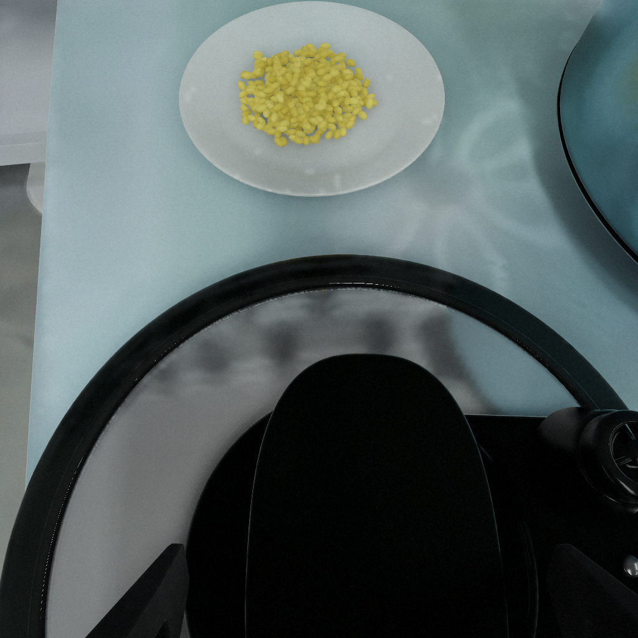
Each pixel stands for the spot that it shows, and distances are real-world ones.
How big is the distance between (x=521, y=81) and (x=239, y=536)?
0.996ft

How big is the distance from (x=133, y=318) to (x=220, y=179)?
0.302ft

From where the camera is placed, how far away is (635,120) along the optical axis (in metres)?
0.181

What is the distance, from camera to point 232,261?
233 mm

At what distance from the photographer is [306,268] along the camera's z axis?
0.629 ft

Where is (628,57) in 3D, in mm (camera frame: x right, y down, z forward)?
(124, -105, 181)

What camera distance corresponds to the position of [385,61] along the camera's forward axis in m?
0.280

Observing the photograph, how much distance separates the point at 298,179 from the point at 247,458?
0.506ft

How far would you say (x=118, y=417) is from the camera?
6.45 inches

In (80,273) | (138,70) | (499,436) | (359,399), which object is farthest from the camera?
(138,70)

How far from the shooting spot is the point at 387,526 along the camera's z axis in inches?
4.02

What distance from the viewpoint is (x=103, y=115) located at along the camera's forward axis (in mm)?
272

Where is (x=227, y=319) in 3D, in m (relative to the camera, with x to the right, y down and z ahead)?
(-0.036, 0.000, 0.179)

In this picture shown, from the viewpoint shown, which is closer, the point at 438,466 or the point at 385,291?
the point at 438,466

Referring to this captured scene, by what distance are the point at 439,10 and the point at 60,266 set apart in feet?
0.974

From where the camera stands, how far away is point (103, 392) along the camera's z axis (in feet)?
0.557
